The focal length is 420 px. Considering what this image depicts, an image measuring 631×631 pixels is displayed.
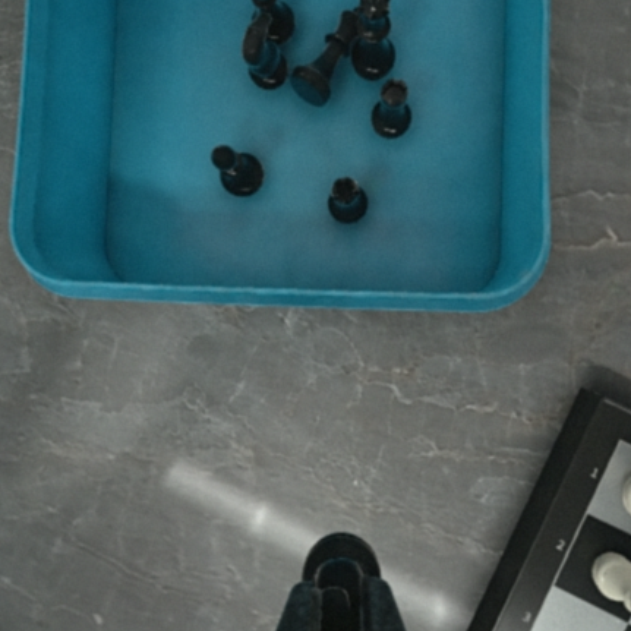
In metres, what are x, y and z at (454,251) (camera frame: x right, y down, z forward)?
(0.063, -0.029, 0.182)

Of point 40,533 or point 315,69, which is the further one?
point 40,533

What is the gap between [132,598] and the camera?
0.214 meters

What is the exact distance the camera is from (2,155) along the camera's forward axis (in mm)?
211

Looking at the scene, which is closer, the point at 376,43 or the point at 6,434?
the point at 376,43

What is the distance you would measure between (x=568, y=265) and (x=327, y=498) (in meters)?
0.152

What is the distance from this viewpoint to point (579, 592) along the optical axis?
0.170 meters

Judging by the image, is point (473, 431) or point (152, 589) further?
point (152, 589)

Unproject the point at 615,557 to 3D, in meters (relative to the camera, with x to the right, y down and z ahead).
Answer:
(0.117, 0.093, 0.164)

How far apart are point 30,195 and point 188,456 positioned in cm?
12.8

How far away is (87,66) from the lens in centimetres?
17.9

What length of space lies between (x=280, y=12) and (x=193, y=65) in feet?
0.157

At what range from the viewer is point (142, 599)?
0.700ft

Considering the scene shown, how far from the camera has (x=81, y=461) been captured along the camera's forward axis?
21.4cm

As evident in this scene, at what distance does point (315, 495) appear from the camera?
0.656 ft

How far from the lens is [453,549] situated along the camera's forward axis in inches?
7.60

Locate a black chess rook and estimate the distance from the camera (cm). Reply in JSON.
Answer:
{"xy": [353, 210], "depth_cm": 17.7}

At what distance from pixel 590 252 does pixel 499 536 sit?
132 millimetres
